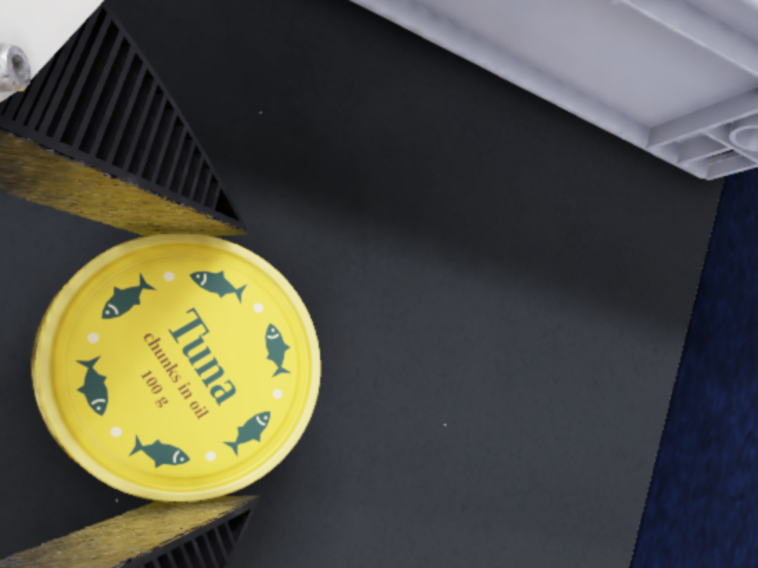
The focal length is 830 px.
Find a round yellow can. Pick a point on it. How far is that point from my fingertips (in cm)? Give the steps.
Where the fingertips would meet: at (221, 366), depth: about 24.6 cm
Round yellow can: at (162, 333), depth: about 21.8 cm
Forward = object depth - fingertip depth = 21.8 - 24.6 = -2.8 cm
Right of the fingertips: about -0.7 cm
Down from the fingertips: about -0.9 cm
Total distance = sqrt(forward^2 + right^2 + down^2) = sqrt((-2.8)^2 + (-0.7)^2 + (-0.9)^2) = 3.0 cm
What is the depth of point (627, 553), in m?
0.361
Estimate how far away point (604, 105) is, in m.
0.346
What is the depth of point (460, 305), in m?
0.323
